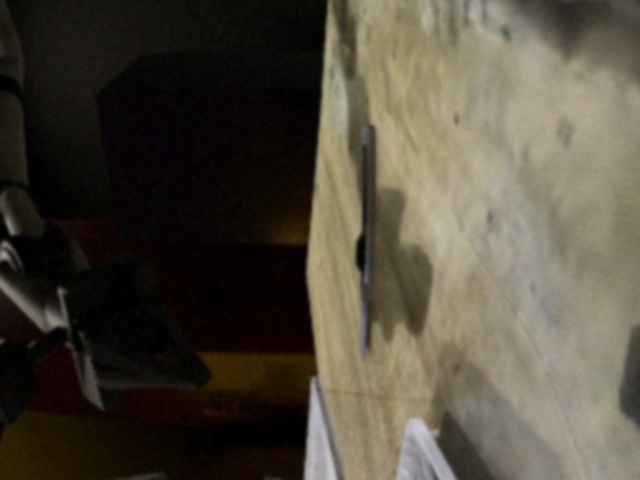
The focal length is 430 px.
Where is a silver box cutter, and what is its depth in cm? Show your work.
Position in the image: (369, 191)
Edges: (365, 125), (365, 346)
Size in pixels = 346 - 125 = 221 px
Real size ≈ 18.8 cm
Depth = focal length * real size / size in pixels = 430 * 18.8 / 221 = 36.6 cm
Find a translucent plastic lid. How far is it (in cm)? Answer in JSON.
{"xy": [322, 415], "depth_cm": 17.2}
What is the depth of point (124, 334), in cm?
28.0
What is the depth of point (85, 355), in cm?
28.2
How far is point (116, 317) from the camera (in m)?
0.282
